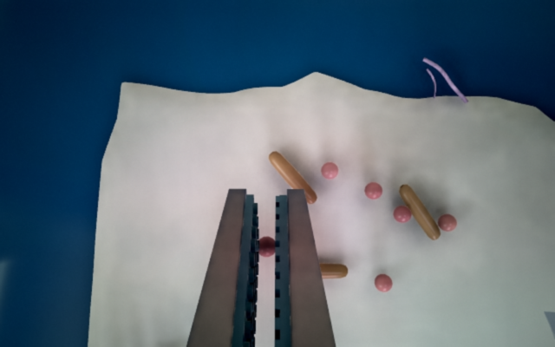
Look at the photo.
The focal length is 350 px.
the brown cylinder at pixel (299, 181) camera range: 5 in
the point at (430, 160) camera distance: 5 in
true distance the brown cylinder at pixel (299, 181) to the loose pink bead at pixel (446, 221): 2 in
